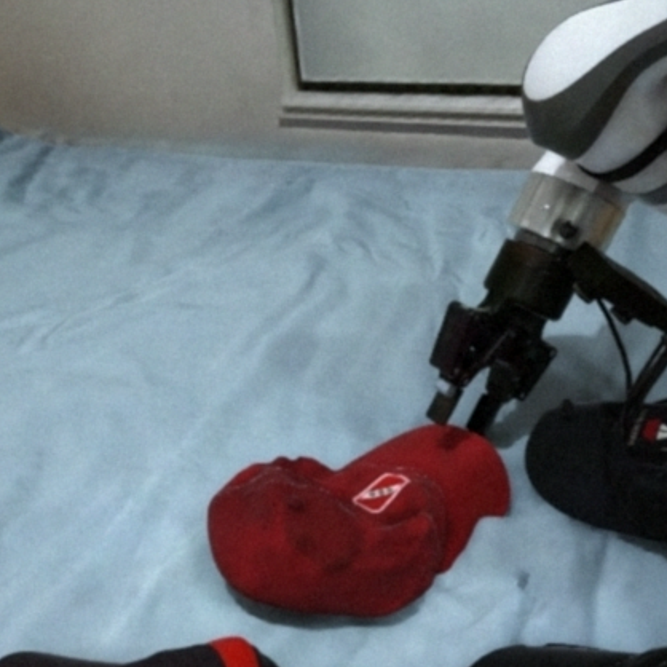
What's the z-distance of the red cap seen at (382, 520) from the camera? 61.5 centimetres
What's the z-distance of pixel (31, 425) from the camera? 84.2 centimetres
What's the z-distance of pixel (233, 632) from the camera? 59.6 centimetres
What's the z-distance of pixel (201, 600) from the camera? 62.2 centimetres
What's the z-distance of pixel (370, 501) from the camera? 63.6 centimetres
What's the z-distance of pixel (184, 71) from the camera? 200.3 centimetres
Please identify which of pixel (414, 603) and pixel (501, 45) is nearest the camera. pixel (414, 603)
